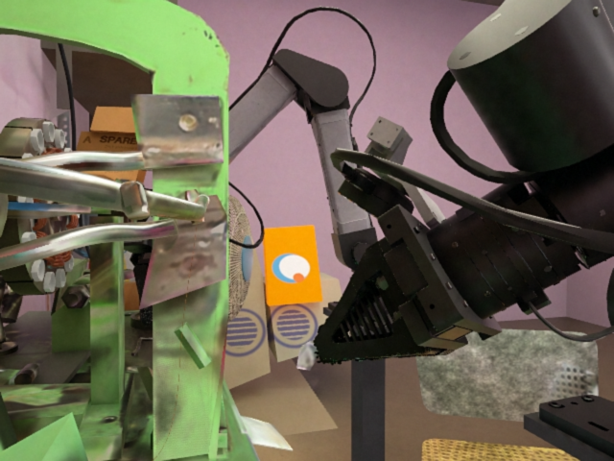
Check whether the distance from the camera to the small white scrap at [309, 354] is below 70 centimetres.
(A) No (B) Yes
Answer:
B
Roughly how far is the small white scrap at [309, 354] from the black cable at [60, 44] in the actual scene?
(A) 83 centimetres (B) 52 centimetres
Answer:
B
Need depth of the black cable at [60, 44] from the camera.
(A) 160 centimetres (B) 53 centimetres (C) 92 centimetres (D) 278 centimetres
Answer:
B
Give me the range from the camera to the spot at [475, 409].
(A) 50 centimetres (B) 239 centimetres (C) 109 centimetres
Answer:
C
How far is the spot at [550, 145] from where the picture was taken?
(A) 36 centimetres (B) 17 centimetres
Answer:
B
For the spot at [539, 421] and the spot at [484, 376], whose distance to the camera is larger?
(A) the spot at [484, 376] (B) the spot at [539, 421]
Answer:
A
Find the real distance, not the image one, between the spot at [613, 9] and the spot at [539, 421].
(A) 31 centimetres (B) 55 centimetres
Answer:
A
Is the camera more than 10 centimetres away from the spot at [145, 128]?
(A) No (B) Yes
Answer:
B
